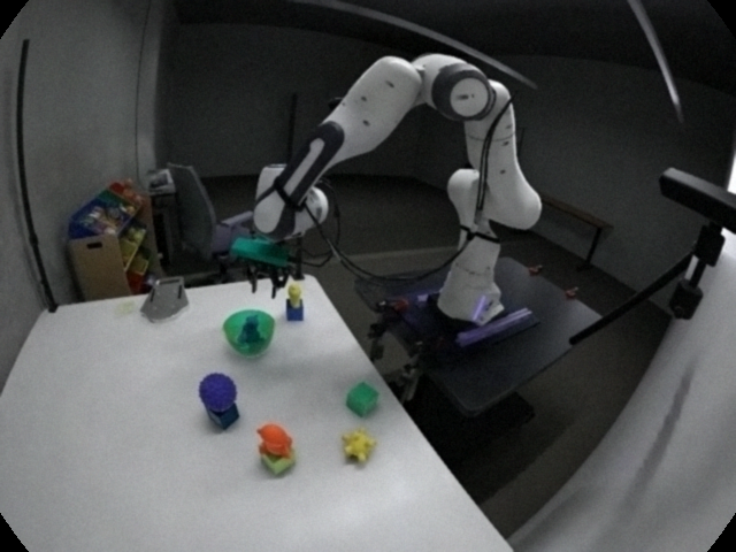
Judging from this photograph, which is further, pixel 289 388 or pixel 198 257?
pixel 198 257

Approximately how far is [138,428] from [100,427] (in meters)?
0.115

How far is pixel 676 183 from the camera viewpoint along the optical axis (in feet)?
0.624

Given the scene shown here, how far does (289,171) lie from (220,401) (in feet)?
1.535

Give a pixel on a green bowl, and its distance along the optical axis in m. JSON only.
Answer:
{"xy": [268, 327], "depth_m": 0.843}

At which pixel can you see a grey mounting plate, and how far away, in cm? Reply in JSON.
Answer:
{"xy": [163, 309], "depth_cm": 85.8}

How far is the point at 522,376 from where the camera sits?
2.261 ft

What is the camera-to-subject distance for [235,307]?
0.972m

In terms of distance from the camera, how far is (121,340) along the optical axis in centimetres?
71.1

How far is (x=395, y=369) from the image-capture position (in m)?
1.652

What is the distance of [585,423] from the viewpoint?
4.326 feet

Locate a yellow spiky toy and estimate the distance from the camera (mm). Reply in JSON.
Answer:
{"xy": [355, 446], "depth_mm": 546}

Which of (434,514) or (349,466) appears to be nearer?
(434,514)

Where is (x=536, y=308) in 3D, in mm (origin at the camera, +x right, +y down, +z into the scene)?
(634, 123, 1009)

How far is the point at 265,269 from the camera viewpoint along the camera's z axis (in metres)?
0.744

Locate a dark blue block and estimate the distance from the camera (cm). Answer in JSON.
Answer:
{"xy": [228, 416], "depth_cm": 57.0}

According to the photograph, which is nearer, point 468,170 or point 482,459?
point 468,170

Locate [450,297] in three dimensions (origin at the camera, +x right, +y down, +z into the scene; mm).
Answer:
(225, 58, 804)

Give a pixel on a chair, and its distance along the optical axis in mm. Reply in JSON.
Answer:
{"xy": [217, 239], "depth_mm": 1842}

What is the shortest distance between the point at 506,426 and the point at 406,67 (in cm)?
133.1

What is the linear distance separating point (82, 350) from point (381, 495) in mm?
958

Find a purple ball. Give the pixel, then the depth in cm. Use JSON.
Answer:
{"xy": [212, 392], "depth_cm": 52.0}

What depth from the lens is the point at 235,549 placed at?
341 millimetres
